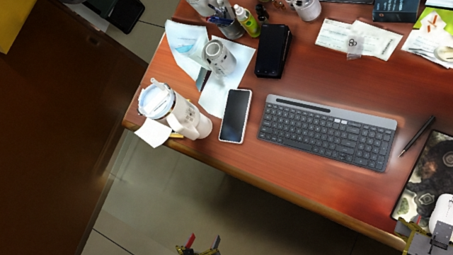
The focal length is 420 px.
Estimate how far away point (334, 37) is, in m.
1.187
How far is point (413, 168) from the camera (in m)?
1.010
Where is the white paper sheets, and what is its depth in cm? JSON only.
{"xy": [210, 91], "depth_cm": 131.4}
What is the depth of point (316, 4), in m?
1.175
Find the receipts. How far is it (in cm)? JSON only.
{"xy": [331, 35], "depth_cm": 119.2}
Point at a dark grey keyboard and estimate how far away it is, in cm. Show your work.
Position in the image: (350, 131)
Edges: (262, 113), (391, 147)
Size in pixels = √((391 - 262)² + (147 - 113)²) = 133 px
True size ≈ 35.9 cm
Distance from the camera = focal length × true size / size in pixels = 420 × 35.9 / 133 = 113.4 cm
